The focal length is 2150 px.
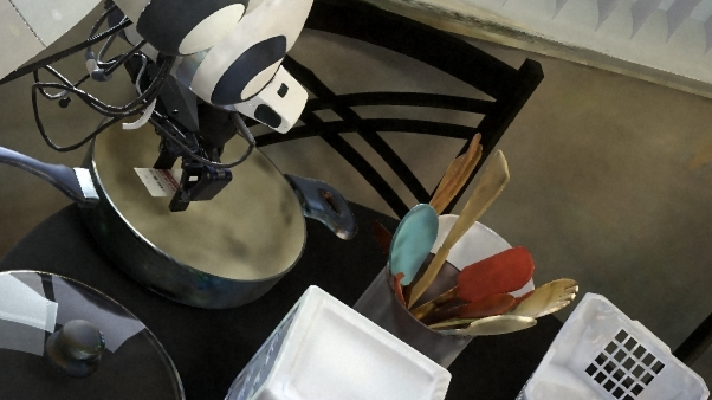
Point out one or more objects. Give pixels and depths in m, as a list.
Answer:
- black chair [498, 117]: 2.904 m
- turquoise spoon [407, 244]: 2.310 m
- white card [162, 185]: 2.447 m
- wooden spatula [467, 219]: 2.411 m

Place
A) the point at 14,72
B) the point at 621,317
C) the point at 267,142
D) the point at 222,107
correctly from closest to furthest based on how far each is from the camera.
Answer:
the point at 14,72 → the point at 222,107 → the point at 621,317 → the point at 267,142

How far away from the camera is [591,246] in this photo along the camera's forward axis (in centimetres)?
341.7

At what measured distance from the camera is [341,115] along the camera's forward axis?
2911 mm

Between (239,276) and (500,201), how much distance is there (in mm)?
883

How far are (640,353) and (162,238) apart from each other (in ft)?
4.713

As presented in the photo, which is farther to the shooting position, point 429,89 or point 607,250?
point 607,250

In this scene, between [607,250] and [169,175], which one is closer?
[169,175]

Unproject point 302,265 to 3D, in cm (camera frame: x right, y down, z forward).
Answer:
(-6.4, 7.8, 255.3)

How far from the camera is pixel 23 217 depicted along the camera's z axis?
3024mm

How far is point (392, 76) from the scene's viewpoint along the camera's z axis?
3.005 meters

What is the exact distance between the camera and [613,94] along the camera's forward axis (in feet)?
10.352

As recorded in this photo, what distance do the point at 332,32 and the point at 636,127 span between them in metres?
0.611

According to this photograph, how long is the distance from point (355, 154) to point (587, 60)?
37.7 cm

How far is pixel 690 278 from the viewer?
3.551 m

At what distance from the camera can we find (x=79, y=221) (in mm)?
2398

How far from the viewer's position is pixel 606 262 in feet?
11.343

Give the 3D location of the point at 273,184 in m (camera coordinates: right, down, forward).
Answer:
(-0.097, -0.019, 2.538)
